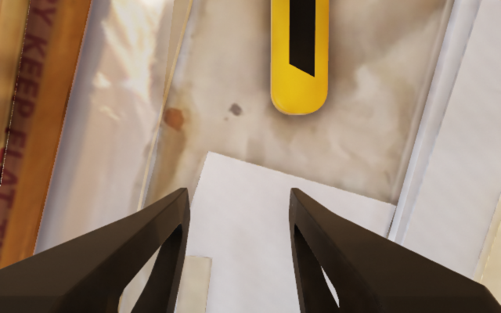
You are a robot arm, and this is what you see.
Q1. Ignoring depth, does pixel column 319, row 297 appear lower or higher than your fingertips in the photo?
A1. lower

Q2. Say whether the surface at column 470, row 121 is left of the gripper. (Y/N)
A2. N

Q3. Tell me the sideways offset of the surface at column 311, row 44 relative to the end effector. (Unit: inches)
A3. 1.3 right

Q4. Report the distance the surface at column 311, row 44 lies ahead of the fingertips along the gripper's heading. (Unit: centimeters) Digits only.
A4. 5.1

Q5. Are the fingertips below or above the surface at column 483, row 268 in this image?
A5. above

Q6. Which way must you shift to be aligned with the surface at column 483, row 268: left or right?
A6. right

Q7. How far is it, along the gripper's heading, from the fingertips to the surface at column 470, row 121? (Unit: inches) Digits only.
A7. 1.7

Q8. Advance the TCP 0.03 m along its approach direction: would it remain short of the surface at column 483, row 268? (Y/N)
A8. N

